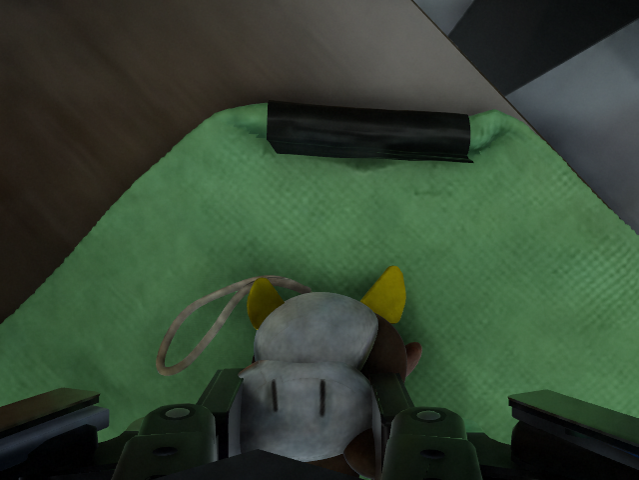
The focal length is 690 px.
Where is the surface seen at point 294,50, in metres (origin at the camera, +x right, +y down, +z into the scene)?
(-0.006, -0.048, 0.175)

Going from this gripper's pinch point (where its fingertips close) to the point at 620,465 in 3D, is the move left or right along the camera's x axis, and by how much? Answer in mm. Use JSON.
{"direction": "right", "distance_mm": 43}

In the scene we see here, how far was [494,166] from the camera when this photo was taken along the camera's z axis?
0.174 m

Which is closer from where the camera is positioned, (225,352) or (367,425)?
(367,425)

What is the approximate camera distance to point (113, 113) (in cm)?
17.6

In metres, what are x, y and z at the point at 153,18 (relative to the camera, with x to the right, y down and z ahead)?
(-0.042, -0.056, 0.175)

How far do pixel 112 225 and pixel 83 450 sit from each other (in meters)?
0.079

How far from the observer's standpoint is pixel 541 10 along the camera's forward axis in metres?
0.426

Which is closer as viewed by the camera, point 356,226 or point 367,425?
point 367,425

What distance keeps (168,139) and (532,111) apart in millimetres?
781

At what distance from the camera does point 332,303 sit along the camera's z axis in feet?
0.512

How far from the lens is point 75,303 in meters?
0.178

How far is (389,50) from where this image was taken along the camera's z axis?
175 mm

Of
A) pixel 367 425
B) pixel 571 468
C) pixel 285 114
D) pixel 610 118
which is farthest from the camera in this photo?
pixel 610 118

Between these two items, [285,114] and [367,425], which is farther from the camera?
[285,114]

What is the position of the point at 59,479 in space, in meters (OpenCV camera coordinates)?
(-0.039, 0.036, 0.105)

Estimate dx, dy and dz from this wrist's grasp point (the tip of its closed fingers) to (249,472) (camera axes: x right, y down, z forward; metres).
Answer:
(0.000, -0.030, -0.134)

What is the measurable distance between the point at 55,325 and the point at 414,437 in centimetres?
11.9

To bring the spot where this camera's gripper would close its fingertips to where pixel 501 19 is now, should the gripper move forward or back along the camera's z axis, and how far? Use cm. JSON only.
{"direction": "forward", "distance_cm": 32.3}

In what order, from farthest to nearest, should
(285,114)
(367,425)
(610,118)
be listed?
(610,118) → (285,114) → (367,425)

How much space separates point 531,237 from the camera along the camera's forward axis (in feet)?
0.575

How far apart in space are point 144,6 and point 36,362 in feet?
0.312

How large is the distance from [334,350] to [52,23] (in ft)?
0.359

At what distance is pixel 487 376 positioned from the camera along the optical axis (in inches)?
7.00

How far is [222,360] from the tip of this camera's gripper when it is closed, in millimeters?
30

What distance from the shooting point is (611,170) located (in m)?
0.882

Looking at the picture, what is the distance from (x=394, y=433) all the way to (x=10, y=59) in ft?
0.447
